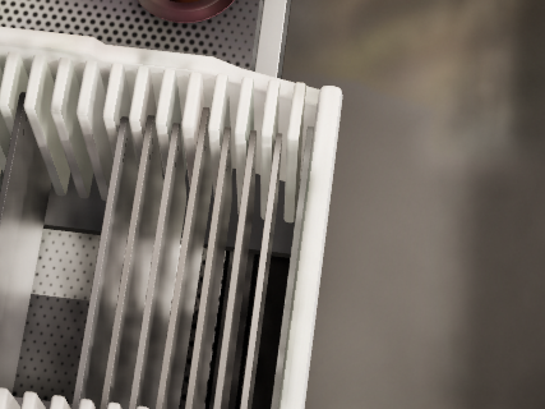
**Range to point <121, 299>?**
1.27 m

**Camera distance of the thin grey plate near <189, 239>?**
1.29 m

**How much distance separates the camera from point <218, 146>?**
1.34 m

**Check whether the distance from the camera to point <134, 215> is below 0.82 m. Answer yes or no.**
No

